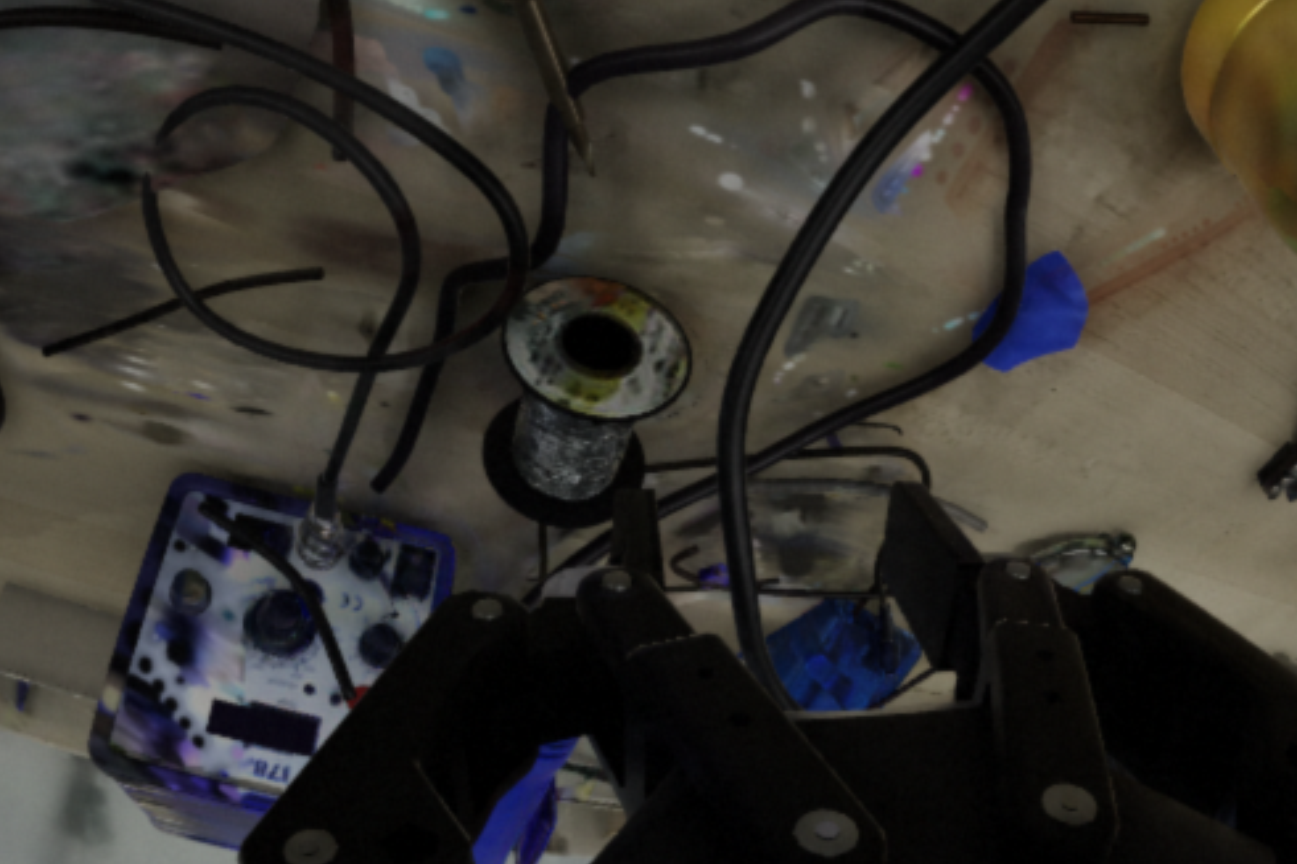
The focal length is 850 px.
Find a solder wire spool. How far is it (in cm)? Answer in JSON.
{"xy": [577, 450], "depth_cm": 23.7}
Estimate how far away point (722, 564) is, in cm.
37.3
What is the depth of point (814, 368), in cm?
26.7
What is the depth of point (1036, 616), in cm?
11.0
